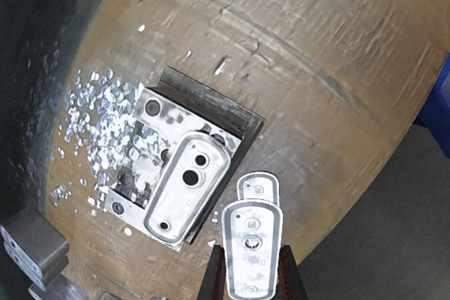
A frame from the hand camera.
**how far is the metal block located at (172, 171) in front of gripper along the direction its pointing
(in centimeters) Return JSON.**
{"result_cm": 2.5}

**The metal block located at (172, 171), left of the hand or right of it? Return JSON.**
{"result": "left"}

